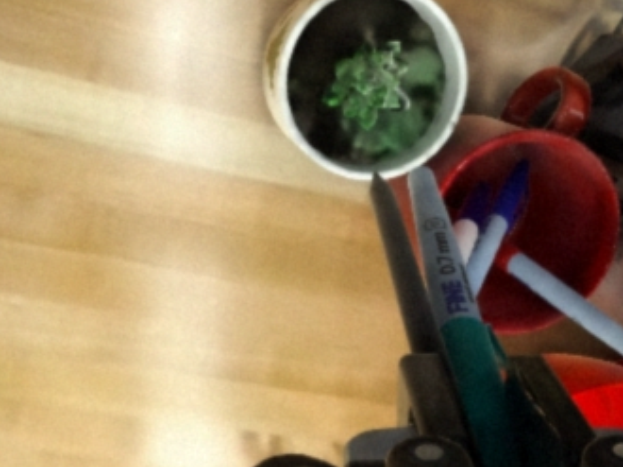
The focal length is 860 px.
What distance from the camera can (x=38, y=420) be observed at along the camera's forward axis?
0.424 m

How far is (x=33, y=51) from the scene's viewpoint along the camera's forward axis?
383 millimetres

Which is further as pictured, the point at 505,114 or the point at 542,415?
the point at 505,114

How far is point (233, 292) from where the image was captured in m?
0.426

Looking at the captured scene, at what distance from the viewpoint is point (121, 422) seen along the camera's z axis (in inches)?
17.00

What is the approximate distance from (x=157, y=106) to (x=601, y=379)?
0.240 meters

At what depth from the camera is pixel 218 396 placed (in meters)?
0.438

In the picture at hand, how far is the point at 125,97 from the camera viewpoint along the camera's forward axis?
394mm

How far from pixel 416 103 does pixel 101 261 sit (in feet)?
0.542

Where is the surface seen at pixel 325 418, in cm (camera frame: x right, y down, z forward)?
(0.8, 9.9, 45.2)

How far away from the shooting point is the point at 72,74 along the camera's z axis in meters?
0.388

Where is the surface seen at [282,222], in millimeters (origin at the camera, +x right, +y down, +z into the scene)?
(-14, -5, 422)

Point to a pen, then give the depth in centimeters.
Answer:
(444, 261), 20.6 centimeters

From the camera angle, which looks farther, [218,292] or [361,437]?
[218,292]

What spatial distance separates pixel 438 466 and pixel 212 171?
307 mm

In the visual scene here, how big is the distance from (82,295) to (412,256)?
0.807ft

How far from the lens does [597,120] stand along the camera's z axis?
0.382 meters

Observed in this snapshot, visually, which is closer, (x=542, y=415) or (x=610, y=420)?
(x=542, y=415)

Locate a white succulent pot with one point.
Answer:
(380,82)
